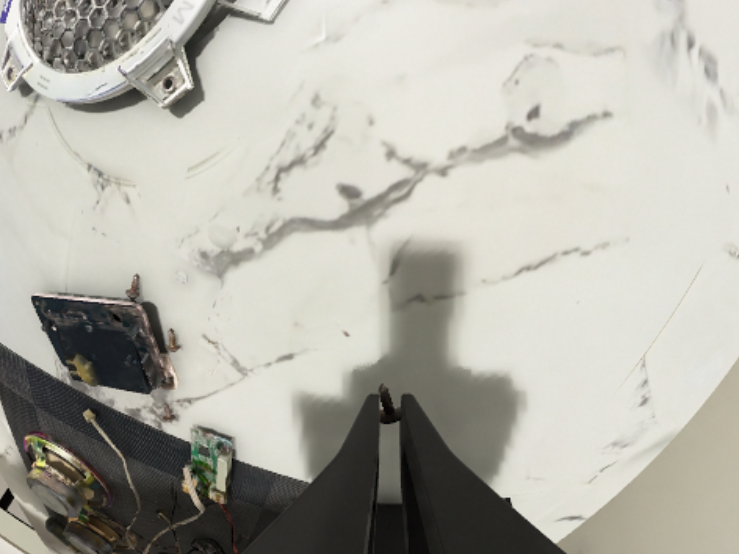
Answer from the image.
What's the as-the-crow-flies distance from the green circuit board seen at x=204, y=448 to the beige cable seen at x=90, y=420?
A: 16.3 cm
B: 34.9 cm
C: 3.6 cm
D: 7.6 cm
D: 7.6 cm

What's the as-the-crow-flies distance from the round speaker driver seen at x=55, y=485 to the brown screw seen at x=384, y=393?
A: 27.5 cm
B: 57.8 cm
A: 27.5 cm

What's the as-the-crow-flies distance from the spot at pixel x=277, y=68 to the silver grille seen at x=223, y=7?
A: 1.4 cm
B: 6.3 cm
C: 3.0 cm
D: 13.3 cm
C: 3.0 cm

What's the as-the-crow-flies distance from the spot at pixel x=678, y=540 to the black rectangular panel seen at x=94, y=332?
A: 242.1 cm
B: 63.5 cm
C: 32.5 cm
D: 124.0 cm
D: 124.0 cm

